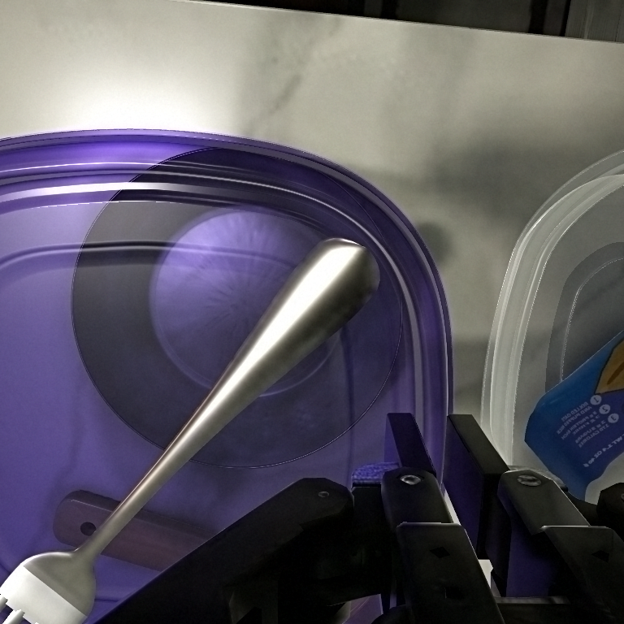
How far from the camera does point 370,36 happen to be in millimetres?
230

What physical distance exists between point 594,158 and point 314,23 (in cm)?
12.9

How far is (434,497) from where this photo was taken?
0.109 meters

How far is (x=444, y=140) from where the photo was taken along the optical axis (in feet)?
0.783

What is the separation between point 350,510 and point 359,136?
17.2 cm

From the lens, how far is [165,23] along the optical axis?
230 mm

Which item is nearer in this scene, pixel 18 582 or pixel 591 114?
pixel 18 582

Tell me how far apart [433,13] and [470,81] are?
95.7 centimetres

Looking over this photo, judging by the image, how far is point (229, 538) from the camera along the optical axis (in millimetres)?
97

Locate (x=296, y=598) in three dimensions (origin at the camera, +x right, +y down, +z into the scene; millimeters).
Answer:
(-3, 58, 114)

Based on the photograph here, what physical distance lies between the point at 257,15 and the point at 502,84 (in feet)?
0.341

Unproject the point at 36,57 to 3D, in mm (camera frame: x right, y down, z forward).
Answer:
(-114, -105, 234)

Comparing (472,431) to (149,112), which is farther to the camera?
(149,112)

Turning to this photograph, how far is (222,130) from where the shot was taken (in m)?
0.239

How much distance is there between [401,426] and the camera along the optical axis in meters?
0.149

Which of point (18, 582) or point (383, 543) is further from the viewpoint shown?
point (18, 582)

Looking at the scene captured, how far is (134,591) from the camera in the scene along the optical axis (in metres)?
0.084
